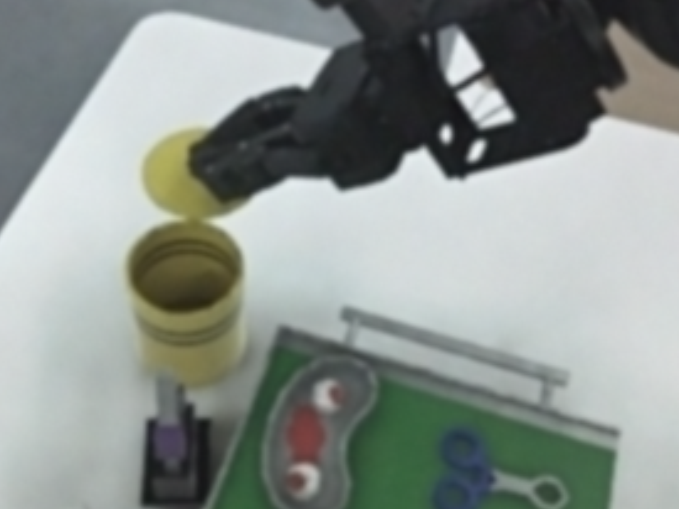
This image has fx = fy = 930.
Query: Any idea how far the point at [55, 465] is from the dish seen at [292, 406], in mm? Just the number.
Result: 183
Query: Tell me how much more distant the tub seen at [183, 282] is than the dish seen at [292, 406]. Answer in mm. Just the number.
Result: 106
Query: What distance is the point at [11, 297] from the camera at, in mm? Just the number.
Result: 745
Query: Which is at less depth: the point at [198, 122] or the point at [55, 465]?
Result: point at [55, 465]
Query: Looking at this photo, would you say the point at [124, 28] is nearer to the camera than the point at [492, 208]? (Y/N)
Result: N
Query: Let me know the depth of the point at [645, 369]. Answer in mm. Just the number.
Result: 754
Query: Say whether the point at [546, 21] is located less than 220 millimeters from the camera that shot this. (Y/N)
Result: N
